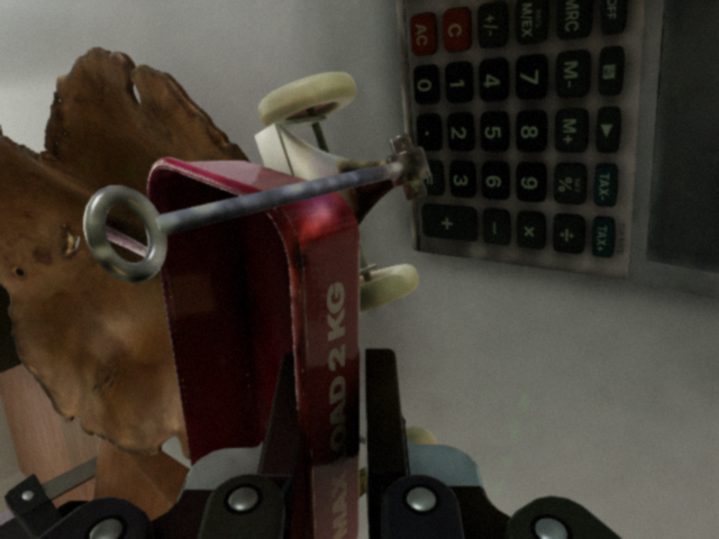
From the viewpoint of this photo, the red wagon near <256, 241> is 0.130 meters away.
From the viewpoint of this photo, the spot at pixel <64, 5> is 0.368 meters away.
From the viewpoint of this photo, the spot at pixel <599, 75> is 0.182 meters away.
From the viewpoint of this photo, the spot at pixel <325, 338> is 0.104 meters away.
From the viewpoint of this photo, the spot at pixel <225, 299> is 0.139 meters away.
